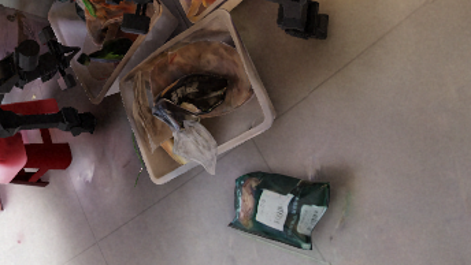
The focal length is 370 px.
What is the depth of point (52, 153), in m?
1.278
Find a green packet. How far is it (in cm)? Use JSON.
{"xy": [300, 201], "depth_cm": 86.1}
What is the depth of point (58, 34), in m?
1.204
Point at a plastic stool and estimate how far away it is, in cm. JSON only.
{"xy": [8, 163], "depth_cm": 112.8}
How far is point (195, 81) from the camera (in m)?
0.914
